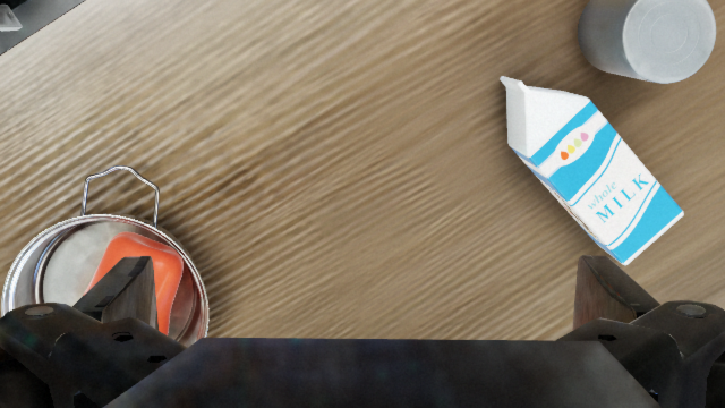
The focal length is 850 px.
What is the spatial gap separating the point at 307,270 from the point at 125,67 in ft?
0.455

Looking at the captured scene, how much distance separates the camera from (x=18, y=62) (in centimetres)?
41.6

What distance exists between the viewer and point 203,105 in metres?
0.427

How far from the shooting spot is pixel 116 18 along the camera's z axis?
41.5cm

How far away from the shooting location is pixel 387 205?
0.446 meters

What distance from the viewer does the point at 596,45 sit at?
0.407 metres

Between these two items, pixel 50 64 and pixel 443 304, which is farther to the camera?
pixel 443 304

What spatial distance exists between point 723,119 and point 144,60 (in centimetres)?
30.1

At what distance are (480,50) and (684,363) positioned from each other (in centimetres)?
33.4

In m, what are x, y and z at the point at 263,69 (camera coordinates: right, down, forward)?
(-0.050, -0.067, 0.425)

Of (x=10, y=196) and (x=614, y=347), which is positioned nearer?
(x=614, y=347)

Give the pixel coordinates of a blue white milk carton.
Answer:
(616, 177)

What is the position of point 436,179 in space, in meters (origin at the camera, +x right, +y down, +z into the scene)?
(0.039, -0.013, 0.445)

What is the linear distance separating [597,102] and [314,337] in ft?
0.638

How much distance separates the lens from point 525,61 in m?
0.434

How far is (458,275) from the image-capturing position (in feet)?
1.503

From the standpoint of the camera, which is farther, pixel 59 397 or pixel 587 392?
pixel 59 397

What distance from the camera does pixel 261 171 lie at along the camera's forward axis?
43.7cm
